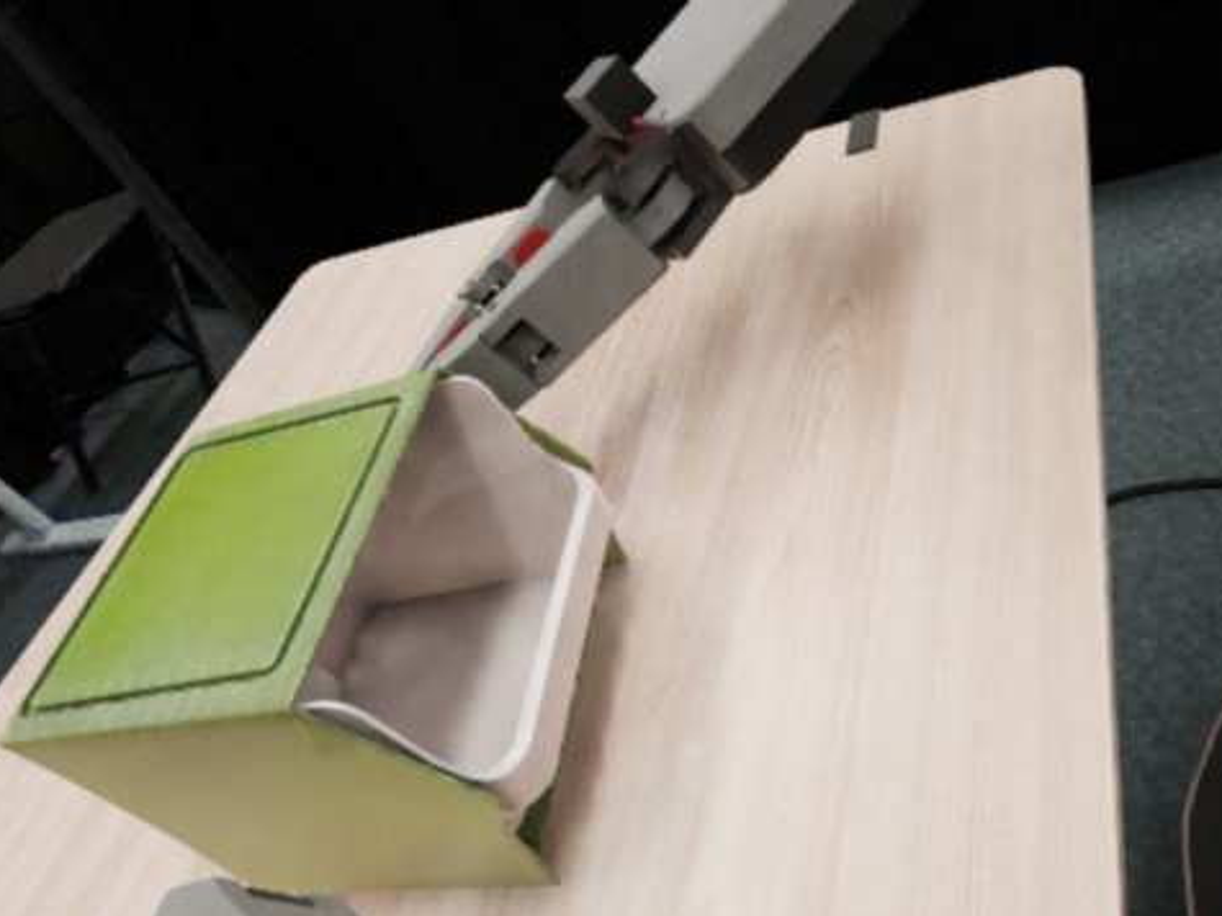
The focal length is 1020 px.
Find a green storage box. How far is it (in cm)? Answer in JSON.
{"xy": [183, 621], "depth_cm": 32.5}
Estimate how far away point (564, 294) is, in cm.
40.3
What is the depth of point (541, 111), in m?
1.64
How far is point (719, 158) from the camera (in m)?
0.39
